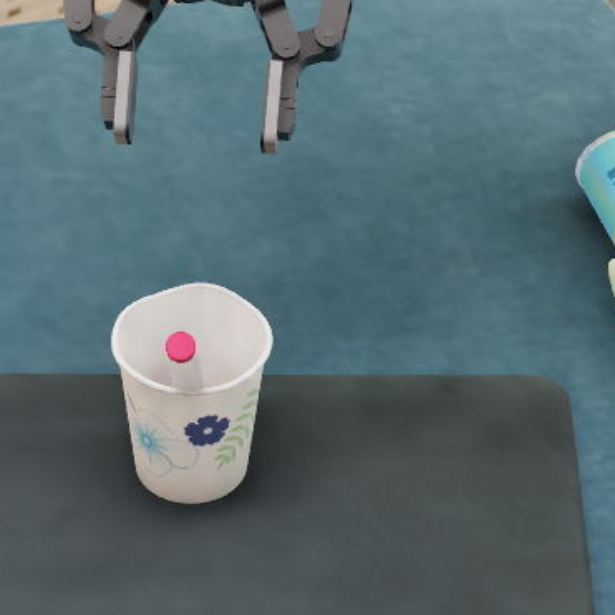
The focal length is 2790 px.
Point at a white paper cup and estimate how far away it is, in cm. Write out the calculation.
Pixel: (183, 466)
Edges: (180, 287), (223, 495)
Size in the image = √((223 - 180)² + (495 - 287)²) = 212 px
Real size ≈ 10.0 cm
Depth = focal length × real size / size in the image = 2790 × 10.0 / 212 = 131.6 cm
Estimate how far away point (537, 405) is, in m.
1.37
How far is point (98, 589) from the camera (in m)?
1.26
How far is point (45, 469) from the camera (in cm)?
132.0
